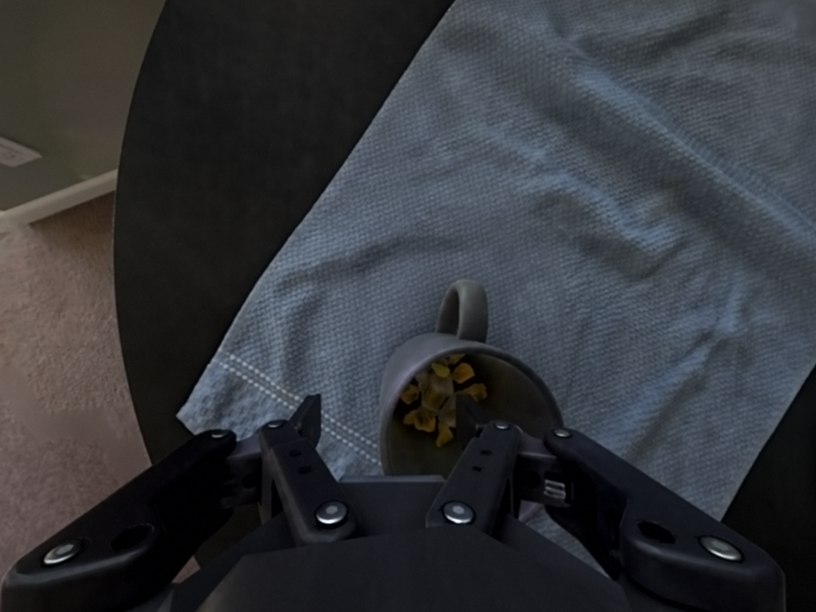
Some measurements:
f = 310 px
How much reach is still needed along the approach axis to get level with the sweet at (436,396)?
(A) 61 mm (B) 40 mm (C) 94 mm
Answer: (B) 40 mm
How much reach is still needed along the approach axis to get level with pixel (645,390)?
(A) 94 mm (B) 44 mm
Answer: (A) 94 mm
How much reach is still needed along the approach axis to get level with pixel (265,26)?
(A) 136 mm (B) 95 mm (C) 66 mm (D) 46 mm
Answer: (B) 95 mm
